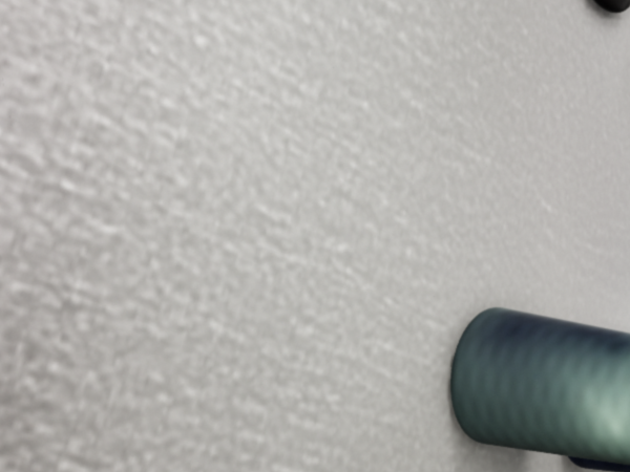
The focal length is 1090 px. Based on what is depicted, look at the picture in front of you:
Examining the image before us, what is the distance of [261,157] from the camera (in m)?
0.348

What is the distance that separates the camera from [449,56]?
41.9cm

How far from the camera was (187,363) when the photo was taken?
32.9cm

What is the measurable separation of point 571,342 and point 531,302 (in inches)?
2.62

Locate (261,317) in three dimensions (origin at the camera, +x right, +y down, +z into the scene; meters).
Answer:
(-0.017, 0.026, 0.352)

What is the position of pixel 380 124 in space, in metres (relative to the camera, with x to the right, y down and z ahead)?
(0.023, -0.040, 0.390)

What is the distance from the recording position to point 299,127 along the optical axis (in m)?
0.360

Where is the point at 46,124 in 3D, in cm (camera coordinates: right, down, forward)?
(-7.2, -3.0, 28.8)

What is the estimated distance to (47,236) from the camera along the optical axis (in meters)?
0.290

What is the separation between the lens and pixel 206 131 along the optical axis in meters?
0.330

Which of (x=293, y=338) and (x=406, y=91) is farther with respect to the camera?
(x=406, y=91)

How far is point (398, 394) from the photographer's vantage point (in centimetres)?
40.6

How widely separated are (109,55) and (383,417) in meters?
0.174

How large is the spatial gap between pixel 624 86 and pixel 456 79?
0.448 feet

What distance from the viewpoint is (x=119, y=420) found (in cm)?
31.2

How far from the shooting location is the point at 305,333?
0.367 metres

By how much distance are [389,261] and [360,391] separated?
0.048m

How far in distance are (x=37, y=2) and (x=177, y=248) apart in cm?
8.4

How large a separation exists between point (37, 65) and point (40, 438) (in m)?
0.100
